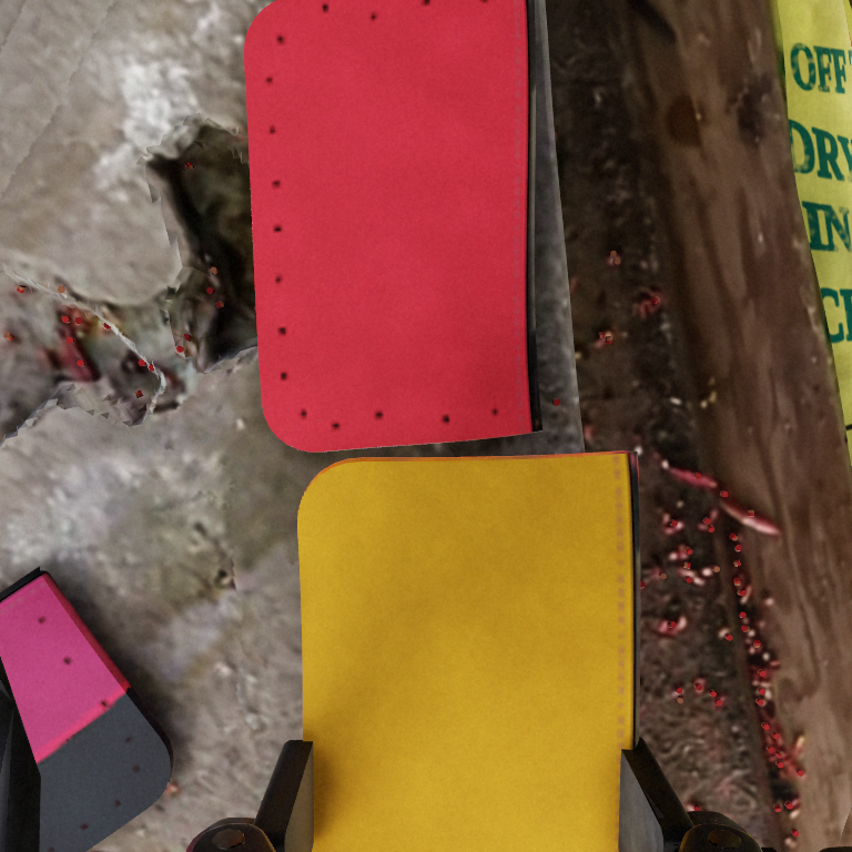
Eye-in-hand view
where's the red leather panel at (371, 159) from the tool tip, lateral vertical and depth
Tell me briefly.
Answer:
Looks like 2 centimetres left, 14 centimetres up and 3 centimetres forward.
